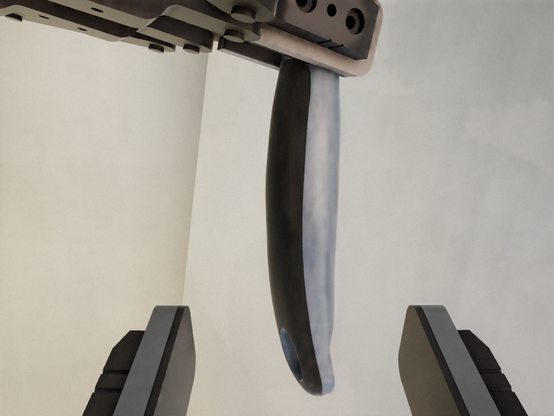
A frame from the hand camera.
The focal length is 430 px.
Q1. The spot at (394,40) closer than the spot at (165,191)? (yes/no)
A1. yes

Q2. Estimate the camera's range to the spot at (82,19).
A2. I'd say 0.108 meters.

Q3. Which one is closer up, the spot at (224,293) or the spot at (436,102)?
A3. The nearer one is the spot at (436,102).

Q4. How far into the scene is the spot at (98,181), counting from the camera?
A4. About 0.376 meters.

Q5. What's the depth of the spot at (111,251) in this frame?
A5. Maybe 0.388 meters.

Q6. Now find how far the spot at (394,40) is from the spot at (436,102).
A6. It's about 0.049 meters.

